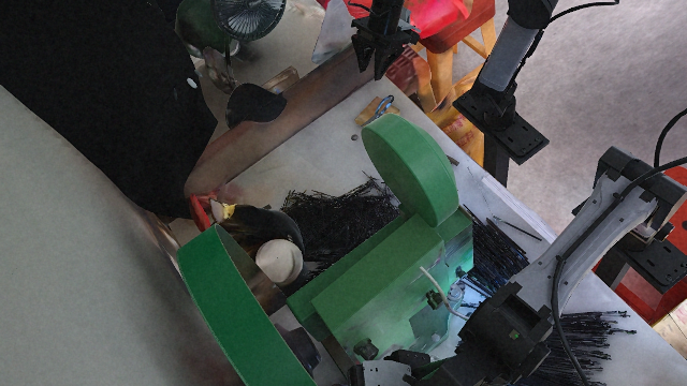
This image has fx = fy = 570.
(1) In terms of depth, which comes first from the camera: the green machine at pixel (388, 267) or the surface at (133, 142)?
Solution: green machine at pixel (388, 267)
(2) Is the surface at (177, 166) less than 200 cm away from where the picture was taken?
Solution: yes
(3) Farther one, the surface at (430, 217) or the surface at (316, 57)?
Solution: surface at (316, 57)
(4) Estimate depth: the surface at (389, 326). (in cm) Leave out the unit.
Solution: 85.1
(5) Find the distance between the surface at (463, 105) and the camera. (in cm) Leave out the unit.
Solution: 123.1
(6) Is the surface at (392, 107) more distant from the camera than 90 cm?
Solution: yes
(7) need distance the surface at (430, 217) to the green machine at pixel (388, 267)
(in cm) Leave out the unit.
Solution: 9.0
